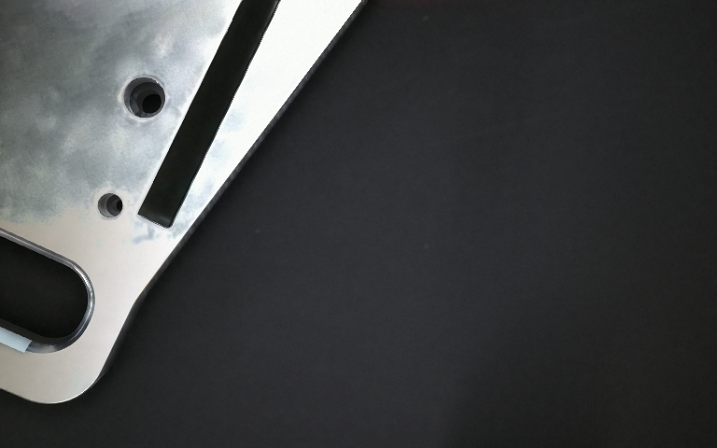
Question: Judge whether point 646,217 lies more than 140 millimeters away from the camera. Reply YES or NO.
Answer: YES.

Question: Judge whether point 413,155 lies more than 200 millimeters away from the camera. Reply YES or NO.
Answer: YES.

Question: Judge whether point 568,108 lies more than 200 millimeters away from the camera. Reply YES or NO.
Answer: YES.

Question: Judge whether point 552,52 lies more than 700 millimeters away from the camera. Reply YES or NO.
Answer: NO.

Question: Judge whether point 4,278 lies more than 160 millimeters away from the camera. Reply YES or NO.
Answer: YES.

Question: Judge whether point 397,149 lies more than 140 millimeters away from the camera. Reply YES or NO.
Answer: YES.

